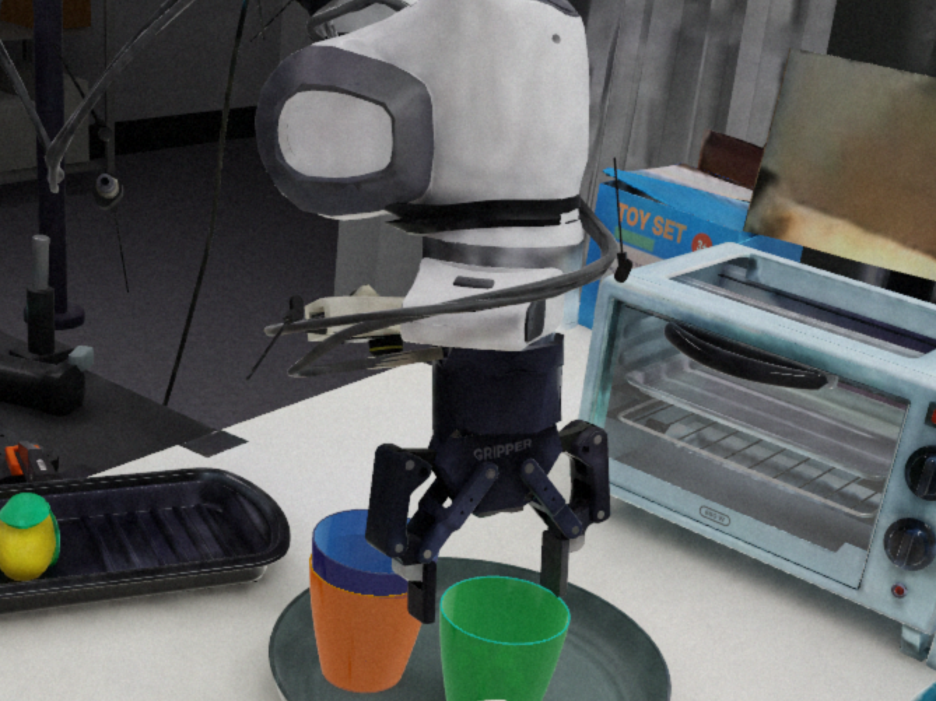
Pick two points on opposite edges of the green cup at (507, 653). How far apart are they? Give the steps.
True size ≈ 7.1 cm
Opposite edges: (439, 632), (555, 668)
Size in the image = √((555 - 439)² + (668 - 632)²) = 121 px
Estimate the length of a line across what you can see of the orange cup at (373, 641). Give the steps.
True size ≈ 6.5 cm
Opposite edges: (312, 615), (409, 656)
Size in the image = √((409 - 312)² + (656 - 615)²) = 105 px
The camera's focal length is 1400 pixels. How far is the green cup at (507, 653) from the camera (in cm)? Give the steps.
Distance = focal length · true size / size in the image = 1400 · 7.1 / 121 = 82.1 cm
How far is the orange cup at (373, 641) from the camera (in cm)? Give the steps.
Distance = focal length · true size / size in the image = 1400 · 6.5 / 105 = 86.7 cm
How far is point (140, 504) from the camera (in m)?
1.048
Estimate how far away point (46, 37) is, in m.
1.364
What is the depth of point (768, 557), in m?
1.042
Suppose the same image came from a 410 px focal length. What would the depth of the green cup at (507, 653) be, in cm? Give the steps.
Distance = focal length · true size / size in the image = 410 · 7.1 / 121 = 24.1 cm
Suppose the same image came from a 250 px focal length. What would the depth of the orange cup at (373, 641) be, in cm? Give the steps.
Distance = focal length · true size / size in the image = 250 · 6.5 / 105 = 15.5 cm
